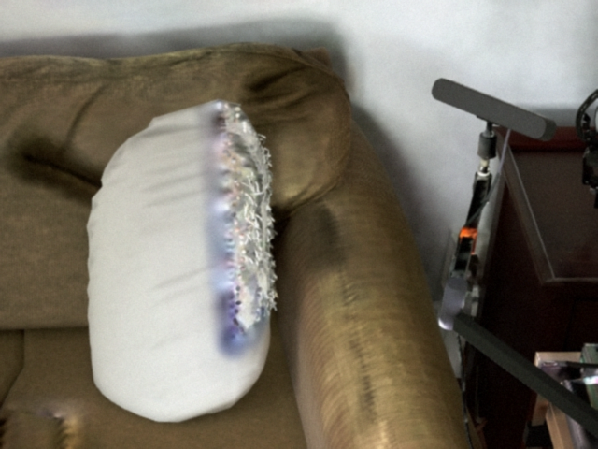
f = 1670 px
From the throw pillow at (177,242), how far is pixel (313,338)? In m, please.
0.25m
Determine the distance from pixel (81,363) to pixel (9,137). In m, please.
0.37m
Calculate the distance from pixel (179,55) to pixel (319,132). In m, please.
0.26m
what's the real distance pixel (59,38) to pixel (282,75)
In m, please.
0.40m
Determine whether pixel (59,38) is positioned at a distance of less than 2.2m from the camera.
nope
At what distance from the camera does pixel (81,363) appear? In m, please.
2.61m
